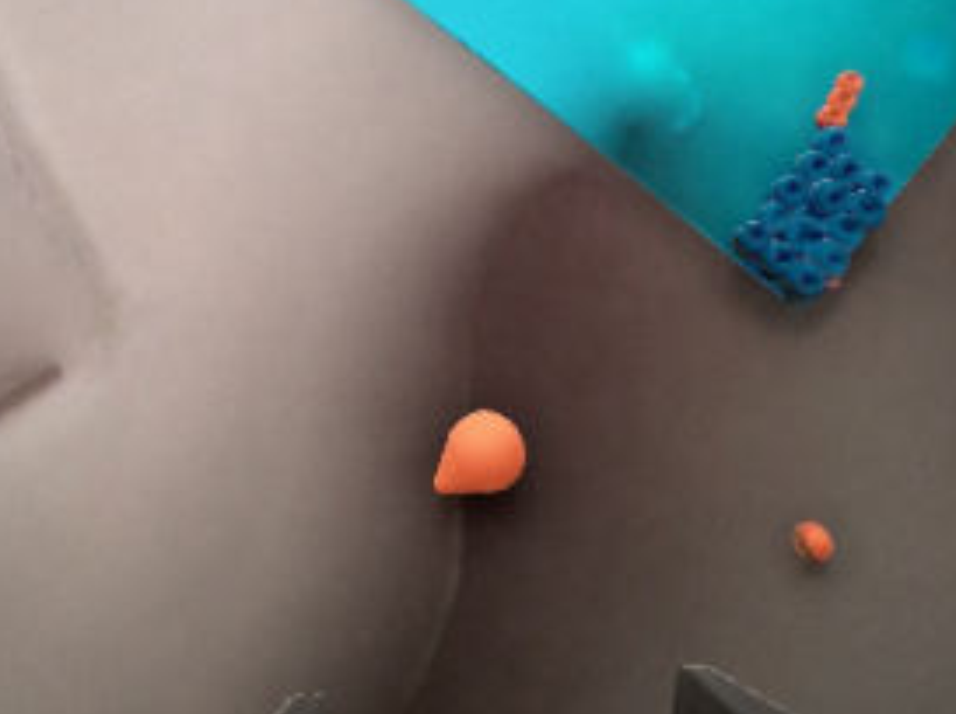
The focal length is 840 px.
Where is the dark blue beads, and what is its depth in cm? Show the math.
Pixel: (824, 166)
Edge pixels: (777, 184), (855, 248)
Apparent size = √((855 - 777)² + (248 - 184)²) = 101 px
True size ≈ 1.7 cm
Distance from the camera = focal length × true size / apparent size = 840 × 1.7 / 101 = 14.1 cm
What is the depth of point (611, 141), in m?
0.157
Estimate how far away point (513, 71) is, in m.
0.160
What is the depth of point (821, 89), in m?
0.159
